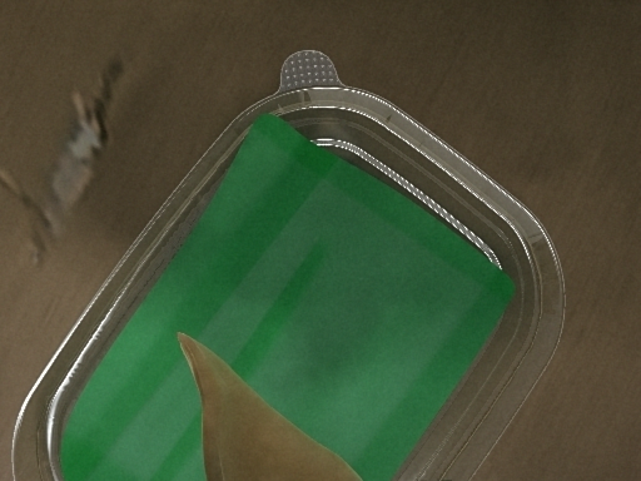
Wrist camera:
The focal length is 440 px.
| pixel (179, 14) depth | 140 mm |
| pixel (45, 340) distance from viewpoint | 141 mm |
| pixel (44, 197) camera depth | 140 mm |
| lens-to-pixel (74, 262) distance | 141 mm |
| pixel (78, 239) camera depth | 141 mm |
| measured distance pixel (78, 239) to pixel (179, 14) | 79 mm |
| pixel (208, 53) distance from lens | 141 mm |
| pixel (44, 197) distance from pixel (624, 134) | 192 mm |
